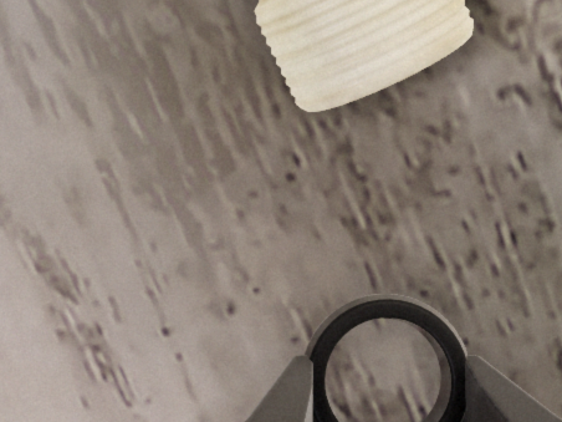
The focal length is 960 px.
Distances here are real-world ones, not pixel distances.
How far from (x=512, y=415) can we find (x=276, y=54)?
6.3 cm

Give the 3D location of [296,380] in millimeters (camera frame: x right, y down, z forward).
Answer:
(2, 24, 138)

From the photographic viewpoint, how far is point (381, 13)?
134mm

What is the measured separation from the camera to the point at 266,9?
142 millimetres

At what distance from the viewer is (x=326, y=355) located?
0.489 feet

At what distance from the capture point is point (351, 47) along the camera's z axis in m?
0.14

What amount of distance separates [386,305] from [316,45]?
0.04 meters

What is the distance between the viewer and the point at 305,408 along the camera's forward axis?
12.5cm

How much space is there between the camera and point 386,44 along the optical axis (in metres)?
0.14

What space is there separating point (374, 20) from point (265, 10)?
0.02m

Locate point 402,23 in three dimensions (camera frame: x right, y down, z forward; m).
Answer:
(0.017, -0.027, 0.135)

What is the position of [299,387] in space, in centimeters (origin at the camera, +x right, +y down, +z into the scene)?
(0.3, 2.5, 13.5)

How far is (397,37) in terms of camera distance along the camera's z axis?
136 millimetres

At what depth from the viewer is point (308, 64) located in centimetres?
14.1

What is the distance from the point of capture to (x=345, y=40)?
5.35 inches
